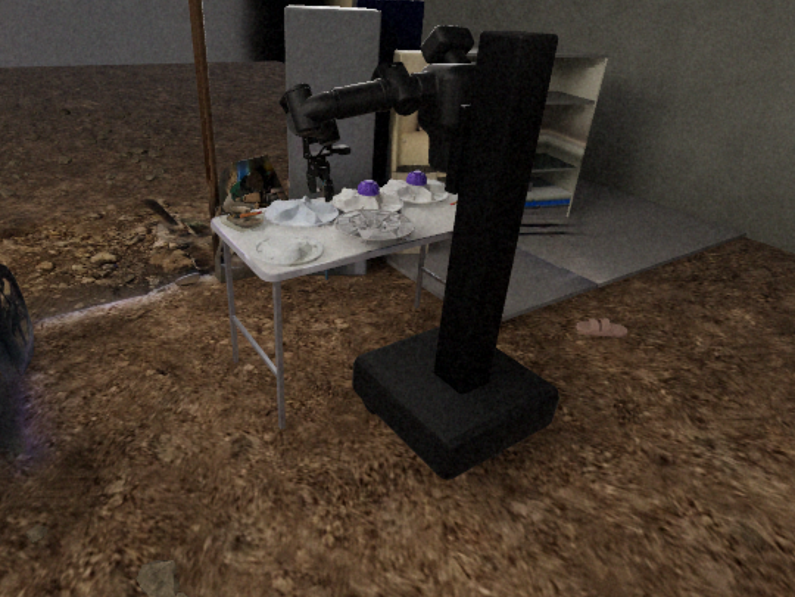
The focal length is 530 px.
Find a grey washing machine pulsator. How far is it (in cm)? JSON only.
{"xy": [392, 221], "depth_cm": 205.3}
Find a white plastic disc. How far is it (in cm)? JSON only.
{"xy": [277, 245], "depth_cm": 187.9}
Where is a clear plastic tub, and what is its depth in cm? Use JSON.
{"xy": [224, 217], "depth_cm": 207.8}
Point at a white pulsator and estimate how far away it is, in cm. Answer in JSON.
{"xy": [407, 192], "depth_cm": 244.7}
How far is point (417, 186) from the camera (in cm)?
245.1
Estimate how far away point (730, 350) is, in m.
2.735
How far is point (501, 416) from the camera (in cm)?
185.5
